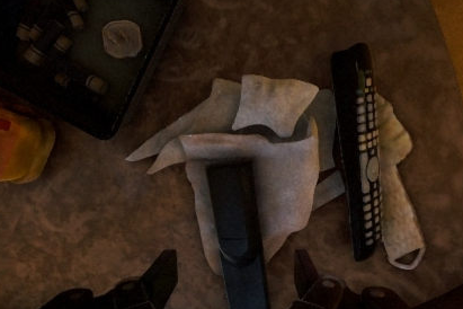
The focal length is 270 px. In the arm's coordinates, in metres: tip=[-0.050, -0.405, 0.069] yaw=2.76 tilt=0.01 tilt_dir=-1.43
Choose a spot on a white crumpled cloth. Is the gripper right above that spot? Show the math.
White crumpled cloth: at (275, 113)
Where the gripper would land: (243, 214)
Offset right in the image ≈ 0.028 m
Offset up in the image ≈ 0.095 m
Image right, in the arm's axes = (cos(yaw), sin(yaw)) = (cos(2.76), sin(2.76)) = (-0.928, 0.372)
Image up, in the arm's axes = (-sin(yaw), cos(yaw)) = (-0.372, -0.928)
Move = offset right * image right + offset up * image up = 0.028 * (-0.928, 0.372) + 0.095 * (-0.372, -0.928) = (-0.061, -0.078) m
Goal = tip + move = (-0.050, -0.405) + (-0.061, -0.078) = (-0.111, -0.483) m
Length of the move = sqrt((-0.061)^2 + (-0.078)^2) = 0.099 m
Lined up (within 0.02 m)? 0.099 >= 0.02, so no
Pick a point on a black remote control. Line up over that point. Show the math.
Black remote control: at (255, 303)
Where the gripper would land: (243, 214)
Offset right in the image ≈ 0.011 m
Offset up in the image ≈ -0.115 m
Image right, in the arm's axes = (cos(yaw), sin(yaw)) = (cos(2.76), sin(2.76)) = (-0.928, 0.372)
Image up, in the arm's axes = (-sin(yaw), cos(yaw)) = (-0.372, -0.928)
Move = offset right * image right + offset up * image up = 0.011 * (-0.928, 0.372) + (-0.115) * (-0.372, -0.928) = (0.033, 0.111) m
Goal = tip + move = (-0.050, -0.405) + (0.033, 0.111) = (-0.017, -0.294) m
Length of the move = sqrt(0.033^2 + 0.111^2) = 0.116 m
Lined up to begin with (within 0.02 m)? 0.116 >= 0.02, so no
